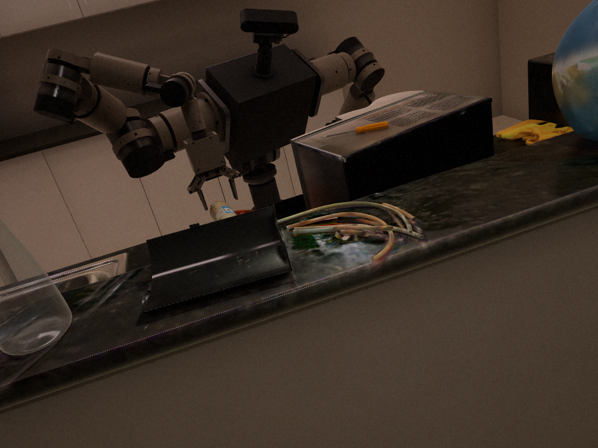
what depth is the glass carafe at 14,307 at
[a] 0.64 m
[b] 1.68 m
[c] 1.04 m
a
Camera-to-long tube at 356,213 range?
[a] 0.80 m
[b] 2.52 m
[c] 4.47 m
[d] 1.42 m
a
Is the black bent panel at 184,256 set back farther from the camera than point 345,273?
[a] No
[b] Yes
b
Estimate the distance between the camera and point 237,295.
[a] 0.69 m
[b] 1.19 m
a
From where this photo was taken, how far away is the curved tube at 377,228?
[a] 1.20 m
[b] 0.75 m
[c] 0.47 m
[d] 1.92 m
b
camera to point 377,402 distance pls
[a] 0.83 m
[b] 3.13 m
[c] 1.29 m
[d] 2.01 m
a
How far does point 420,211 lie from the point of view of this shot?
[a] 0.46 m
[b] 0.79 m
b
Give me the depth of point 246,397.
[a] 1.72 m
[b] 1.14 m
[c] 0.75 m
c
